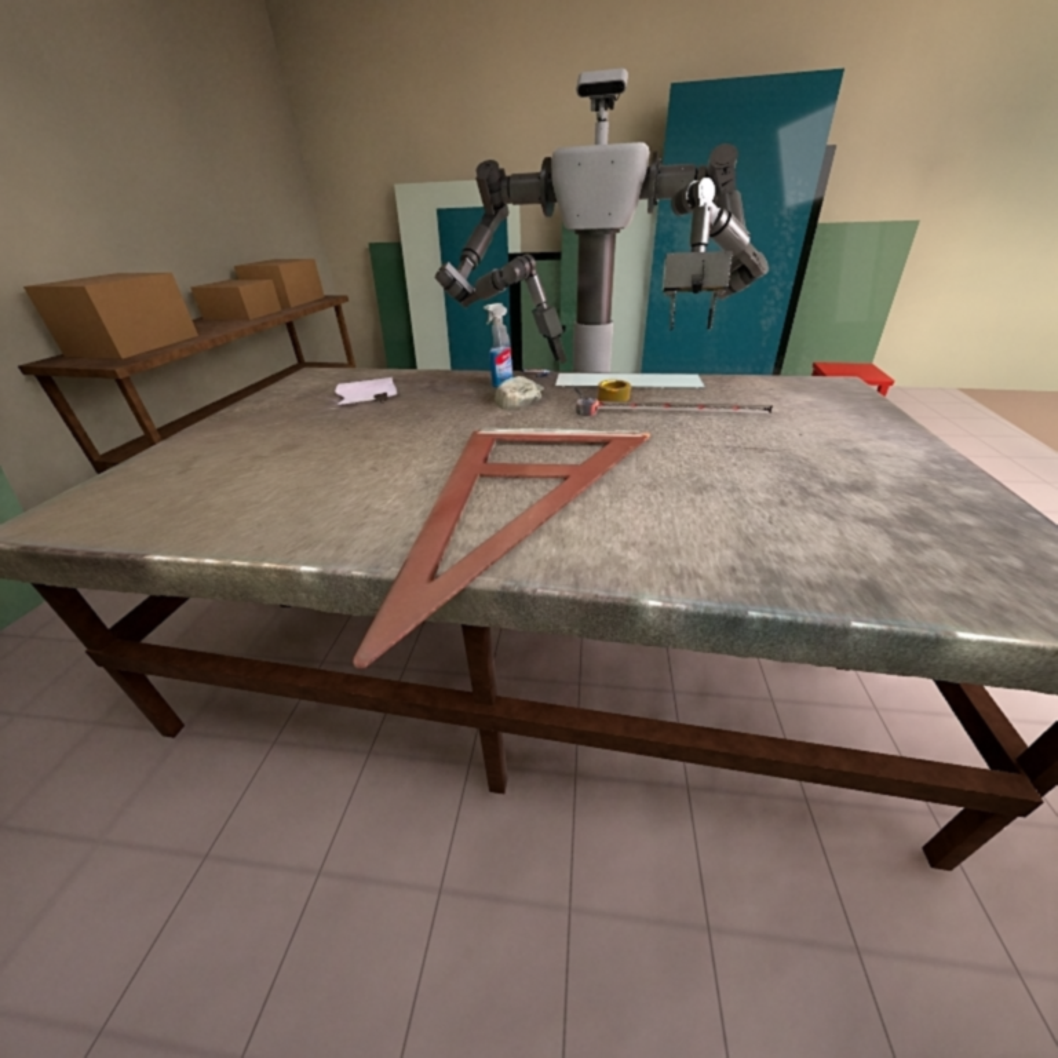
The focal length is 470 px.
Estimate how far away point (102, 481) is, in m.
1.17
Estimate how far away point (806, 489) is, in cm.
102.2
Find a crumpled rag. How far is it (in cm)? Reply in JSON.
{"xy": [524, 391], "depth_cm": 152.5}
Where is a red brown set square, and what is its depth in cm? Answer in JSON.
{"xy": [431, 544], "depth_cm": 88.6}
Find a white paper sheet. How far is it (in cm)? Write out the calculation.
Pixel: (354, 396)
Edges: (341, 395), (396, 389)
Apparent span = √((396 − 341)² + (395 − 389)²) = 55 px
Real span ≈ 18.7 cm
Depth = focal length × real span ÷ apparent span = 470 × 18.7 ÷ 55 = 159.8 cm
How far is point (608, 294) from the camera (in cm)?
178.8
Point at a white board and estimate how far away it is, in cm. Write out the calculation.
Pixel: (656, 379)
Edges: (556, 380), (701, 380)
Apparent span = 701 − 556 = 145 px
Real span ≈ 50.7 cm
Depth = focal length × real span ÷ apparent span = 470 × 50.7 ÷ 145 = 164.3 cm
